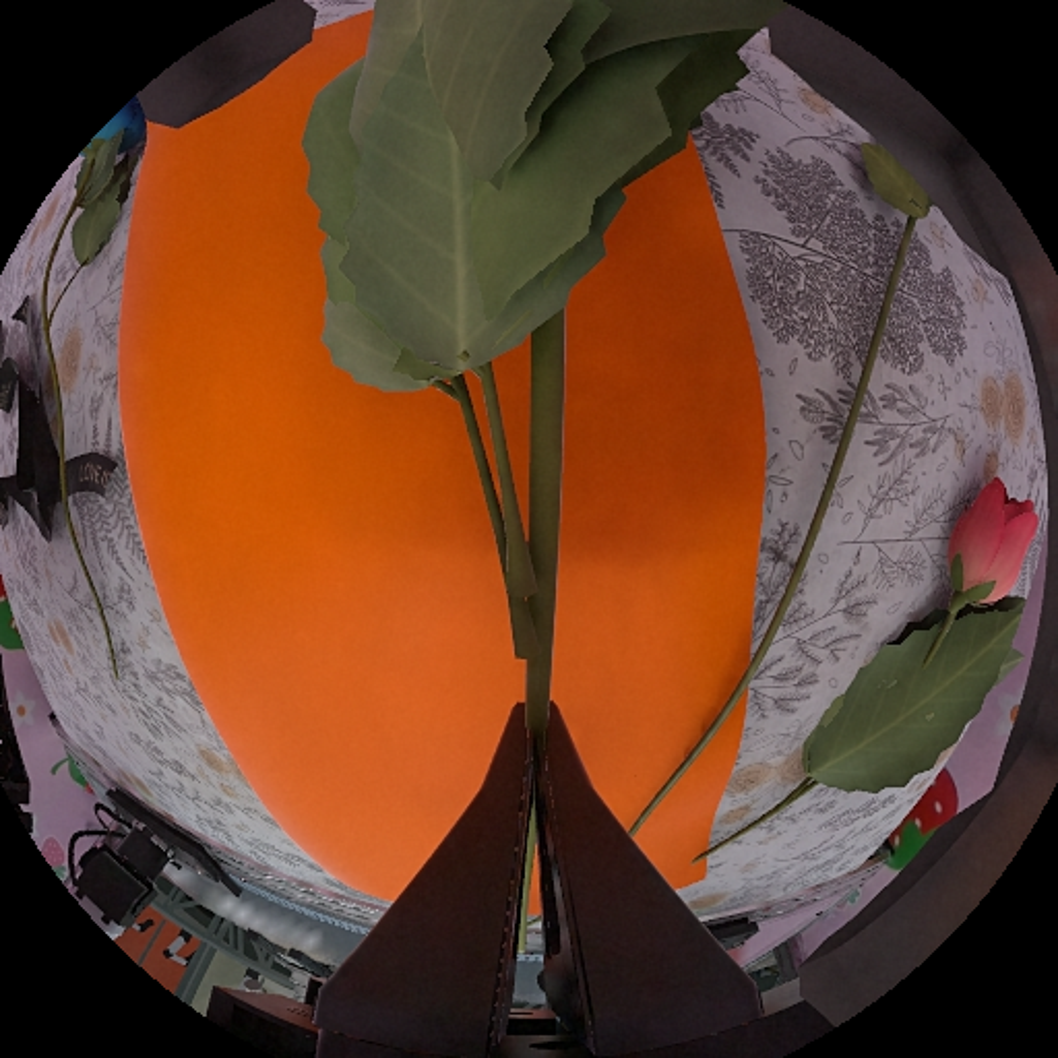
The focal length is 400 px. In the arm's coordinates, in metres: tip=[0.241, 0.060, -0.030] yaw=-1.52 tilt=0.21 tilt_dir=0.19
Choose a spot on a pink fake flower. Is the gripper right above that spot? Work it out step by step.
Pink fake flower: at (829, 490)
Where the gripper would land: (538, 629)
Error right in the image ~ 0.105 m
Error up in the image ~ 0.056 m
Image right, in the arm's axes = (cos(yaw), sin(yaw)) = (cos(-1.52), sin(-1.52)) = (0.051, -0.999)
Image up, in the arm's axes = (-sin(yaw), cos(yaw)) = (0.999, 0.051)
Move = error right * image right + error up * image up = 0.105 * (0.051, -0.999) + 0.056 * (0.999, 0.051) = (0.061, -0.102) m
Target = tip + move = (0.241, 0.060) + (0.061, -0.102) = (0.302, -0.042) m
Length of the move = sqrt(0.061**2 + (-0.102)**2) = 0.119 m
Lined up (within 0.02 m)? 0.119 >= 0.02, so no
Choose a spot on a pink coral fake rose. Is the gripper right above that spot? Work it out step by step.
Pink coral fake rose: at (966, 656)
Where the gripper would land: (538, 629)
Error right in the image ~ 0.232 m
Error up in the image ~ -0.021 m
Image right, in the arm's axes = (cos(yaw), sin(yaw)) = (cos(-1.52), sin(-1.52)) = (0.051, -0.999)
Image up, in the arm's axes = (-sin(yaw), cos(yaw)) = (0.999, 0.051)
Move = error right * image right + error up * image up = 0.232 * (0.051, -0.999) + (-0.021) * (0.999, 0.051) = (-0.009, -0.233) m
Target = tip + move = (0.241, 0.060) + (-0.009, -0.233) = (0.232, -0.173) m
Length of the move = sqrt((-0.009)**2 + (-0.233)**2) = 0.233 m
Lined up (within 0.02 m)? 0.233 >= 0.02, so no
